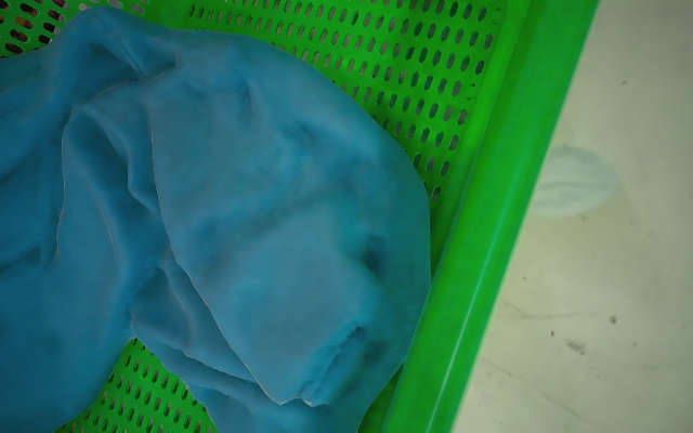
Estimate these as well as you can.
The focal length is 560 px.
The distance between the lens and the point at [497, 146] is 14cm.
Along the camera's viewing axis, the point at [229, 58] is 23cm out.
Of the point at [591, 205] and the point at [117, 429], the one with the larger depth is the point at [117, 429].
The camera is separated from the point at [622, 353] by 21cm.
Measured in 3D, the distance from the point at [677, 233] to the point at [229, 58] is 19cm.
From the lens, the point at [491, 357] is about 23cm away.
